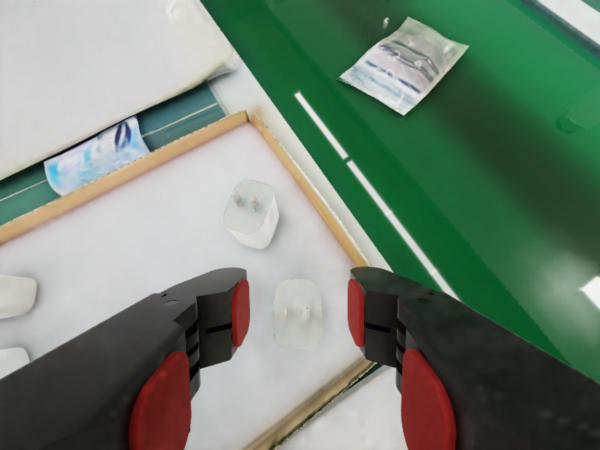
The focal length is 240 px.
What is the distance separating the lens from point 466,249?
235mm

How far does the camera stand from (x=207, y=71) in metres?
0.276

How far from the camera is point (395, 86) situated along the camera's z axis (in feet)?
0.940

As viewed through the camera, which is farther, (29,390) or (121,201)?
(121,201)

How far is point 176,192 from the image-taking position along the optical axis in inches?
8.96

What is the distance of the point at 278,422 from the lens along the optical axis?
0.558 ft

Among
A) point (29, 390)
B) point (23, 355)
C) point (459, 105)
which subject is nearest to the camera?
point (29, 390)

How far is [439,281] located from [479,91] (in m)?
0.249

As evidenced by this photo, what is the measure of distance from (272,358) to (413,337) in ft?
0.442

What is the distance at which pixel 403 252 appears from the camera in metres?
0.235

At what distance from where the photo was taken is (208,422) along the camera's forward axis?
0.558ft

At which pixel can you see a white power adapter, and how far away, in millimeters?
(249, 218), 169 millimeters

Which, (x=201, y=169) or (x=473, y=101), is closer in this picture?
(x=201, y=169)

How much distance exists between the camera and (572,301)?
8.65 inches

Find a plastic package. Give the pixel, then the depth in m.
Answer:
(392, 62), 0.297 m

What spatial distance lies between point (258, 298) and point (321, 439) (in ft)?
0.352

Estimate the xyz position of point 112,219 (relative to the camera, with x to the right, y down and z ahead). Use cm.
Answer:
(-17.1, -0.5, 21.9)

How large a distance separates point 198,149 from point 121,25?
0.731ft

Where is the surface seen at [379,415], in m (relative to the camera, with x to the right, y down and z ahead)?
(0.057, 0.137, 0.173)
